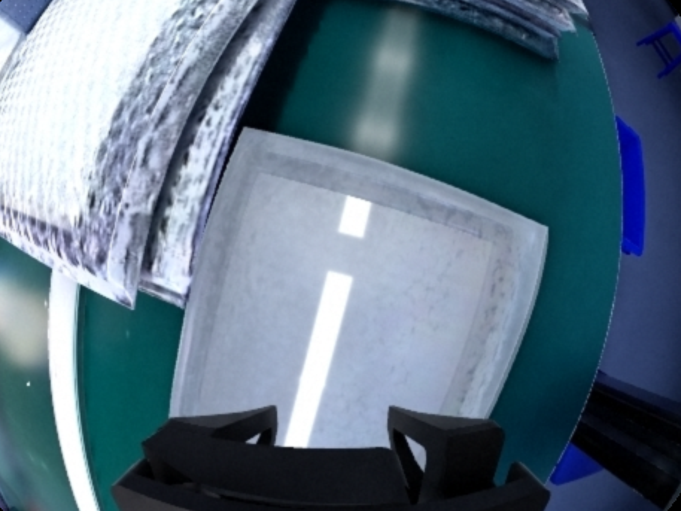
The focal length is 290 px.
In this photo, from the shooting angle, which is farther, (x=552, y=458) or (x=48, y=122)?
(x=552, y=458)

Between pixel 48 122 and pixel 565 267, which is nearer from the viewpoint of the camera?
pixel 48 122

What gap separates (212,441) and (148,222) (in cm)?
7.8

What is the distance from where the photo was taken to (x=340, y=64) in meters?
0.168

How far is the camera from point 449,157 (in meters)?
0.165

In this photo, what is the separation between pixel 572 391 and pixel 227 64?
11.92 inches

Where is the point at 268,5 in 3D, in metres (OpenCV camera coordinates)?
(-0.034, -0.123, 0.101)

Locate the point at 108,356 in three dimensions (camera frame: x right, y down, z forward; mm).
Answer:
(-175, 77, 159)

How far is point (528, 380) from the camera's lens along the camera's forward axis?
15.8 cm

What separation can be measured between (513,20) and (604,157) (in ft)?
0.454

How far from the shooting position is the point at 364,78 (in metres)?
0.167

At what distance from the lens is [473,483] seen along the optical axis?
0.211 ft

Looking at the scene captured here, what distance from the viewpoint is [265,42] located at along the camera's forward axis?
107 mm

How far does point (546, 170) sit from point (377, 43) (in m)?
0.151

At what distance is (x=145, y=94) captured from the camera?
7.9 centimetres

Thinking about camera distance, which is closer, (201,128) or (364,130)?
(201,128)

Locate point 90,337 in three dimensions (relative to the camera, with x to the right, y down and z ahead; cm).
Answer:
(-19.5, 6.5, 16.0)

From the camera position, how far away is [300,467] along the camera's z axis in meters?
0.057

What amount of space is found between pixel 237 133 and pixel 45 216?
0.124 meters

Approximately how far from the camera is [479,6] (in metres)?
0.152

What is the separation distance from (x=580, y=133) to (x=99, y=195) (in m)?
0.312
